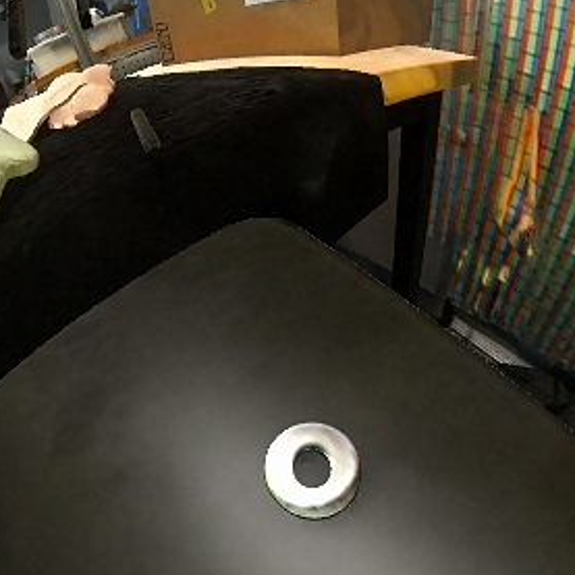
Which is closest to the camera between the point at [59, 291] and the peach shirt at [81, 102]?
Answer:
point at [59, 291]
is the washer at [285, 484] further away than 15 cm from cam
Yes or no?
Answer:
No
Does the camera see the point at [160, 497] from a shorter distance than the point at [177, 57]? Yes or no?
Answer:
Yes
At what distance from the camera does the point at [281, 395] appear, in centimetres? Just the number.
Answer:
8.7
Need depth of the point at [21, 243] from the camera. Answer in centimetres. Just the number.
Answer:
17.0
Give me the range from the camera to the point at [409, 407]. Answer in centimetres. Just the number.
Answer:
7.9
Work out how far the point at [439, 497] is from the washer at [285, 484]. Answer in centimetres. Just the number.
Answer:
3.2
How far is the peach shirt at [81, 102] to the point at [281, 395], in centimetres? Just the number.
Answer:
44.5
